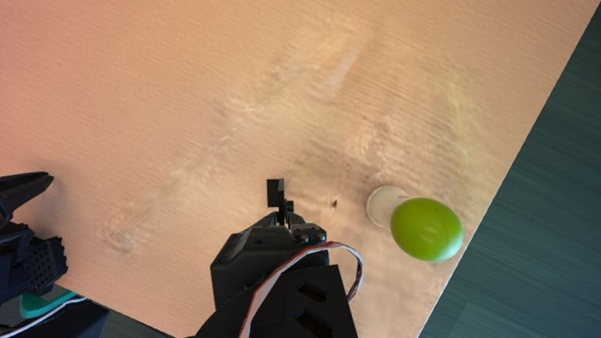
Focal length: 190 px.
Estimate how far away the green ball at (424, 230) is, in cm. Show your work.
True size ~ 5.9 cm
Edge pixels: (404, 251), (448, 207)
Apparent size = sqrt((448 - 404)**2 + (251 - 207)**2) = 62 px
Depth = focal length * true size / apparent size = 190 * 5.9 / 62 = 18.1 cm
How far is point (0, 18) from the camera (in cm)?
27.6
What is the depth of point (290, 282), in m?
0.089
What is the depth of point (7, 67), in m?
0.281
